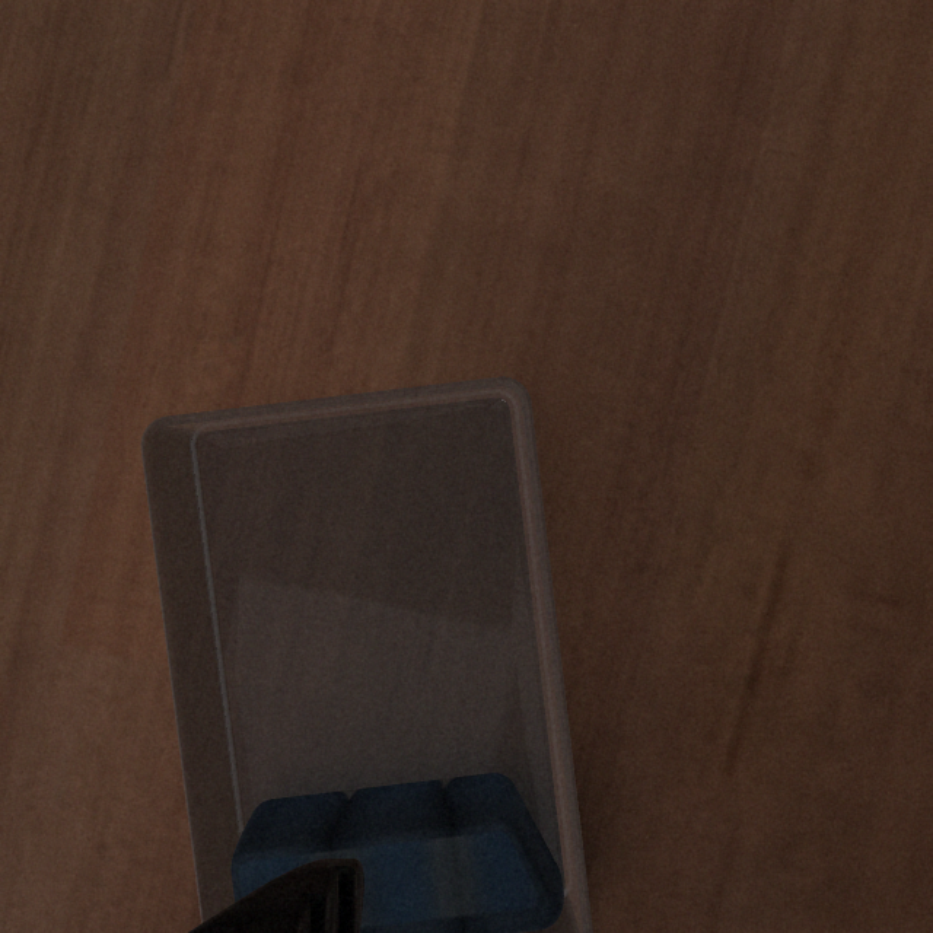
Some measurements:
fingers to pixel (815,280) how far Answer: About 0.108 m straight-line.
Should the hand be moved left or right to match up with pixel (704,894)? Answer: right
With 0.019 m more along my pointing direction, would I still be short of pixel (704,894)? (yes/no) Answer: Yes.
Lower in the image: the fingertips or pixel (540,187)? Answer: In the image, the fingertips appear lower than pixel (540,187).
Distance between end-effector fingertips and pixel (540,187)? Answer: Approximately 0.107 m.
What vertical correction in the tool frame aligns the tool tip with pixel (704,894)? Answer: Shift 0.023 m down to line up.
